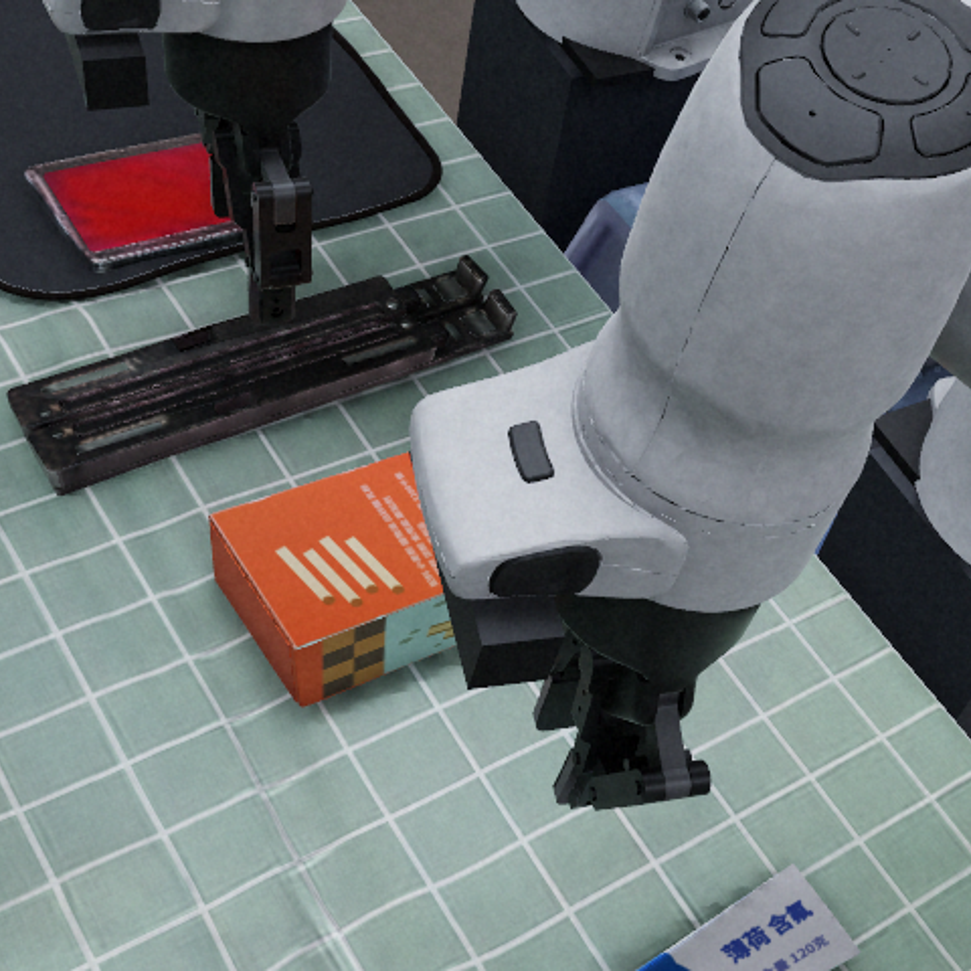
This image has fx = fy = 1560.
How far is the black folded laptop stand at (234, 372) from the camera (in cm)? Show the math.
Actual span ≈ 27.0 cm
Endpoints: (28, 445), (485, 285)
Span in the image = sqrt((485 - 28)^2 + (445 - 285)^2) = 484 px
Distance from the camera = focal length * actual span / span in the image = 1560 * 27.0 / 484 = 87.0 cm
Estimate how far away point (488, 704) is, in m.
0.745
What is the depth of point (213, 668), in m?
0.723
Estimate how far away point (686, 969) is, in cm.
66.1
